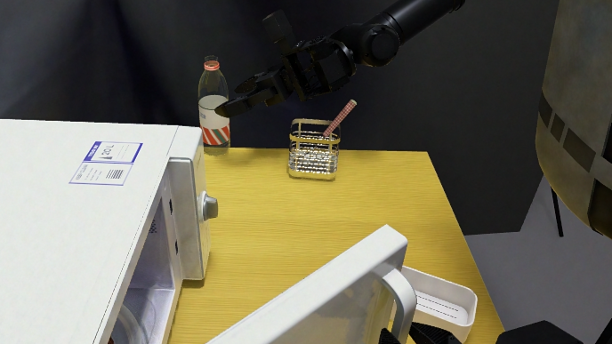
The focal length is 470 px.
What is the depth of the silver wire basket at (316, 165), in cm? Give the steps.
Real size ≈ 10.6 cm
Opposite edges: (289, 147), (338, 150)
Apparent size = √((338 - 289)² + (150 - 147)²) = 49 px
Distance = focal length × real size / apparent size = 470 × 10.6 / 49 = 101.7 cm
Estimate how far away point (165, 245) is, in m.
0.635
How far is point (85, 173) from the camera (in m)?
0.571
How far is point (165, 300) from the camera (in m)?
0.668
